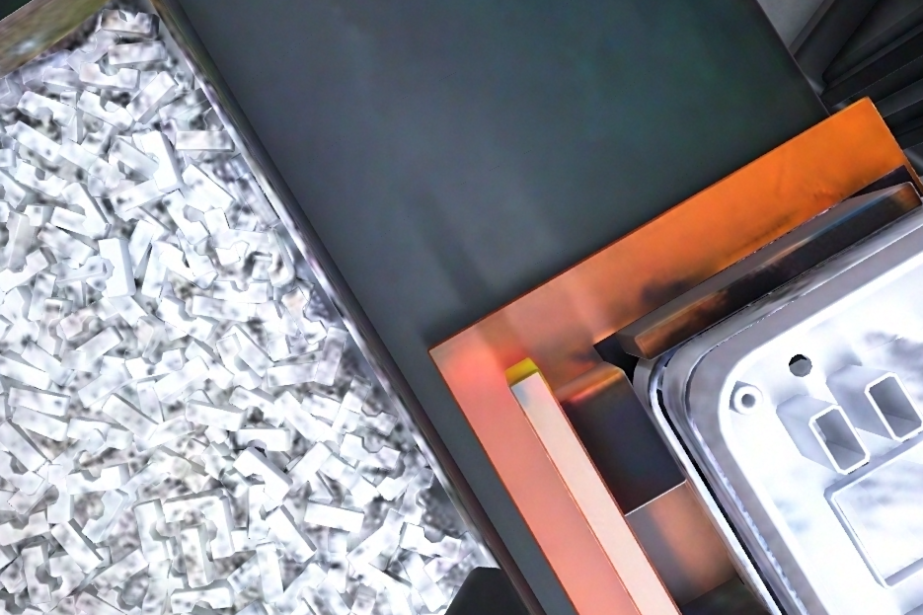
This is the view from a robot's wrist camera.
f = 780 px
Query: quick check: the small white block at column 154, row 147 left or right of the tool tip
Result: left
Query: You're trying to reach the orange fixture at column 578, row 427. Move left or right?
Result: right
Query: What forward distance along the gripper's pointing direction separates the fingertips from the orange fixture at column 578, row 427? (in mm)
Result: roughly 94 mm
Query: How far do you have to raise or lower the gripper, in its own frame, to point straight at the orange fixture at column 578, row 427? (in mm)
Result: 24 mm down
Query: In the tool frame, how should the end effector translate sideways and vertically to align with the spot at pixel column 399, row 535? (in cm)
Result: 2.7 cm to the left and 6.4 cm down
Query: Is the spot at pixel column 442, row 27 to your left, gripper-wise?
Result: yes
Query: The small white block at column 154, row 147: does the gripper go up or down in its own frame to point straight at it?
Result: up
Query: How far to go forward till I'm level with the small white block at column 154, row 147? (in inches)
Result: roughly 5.0 in
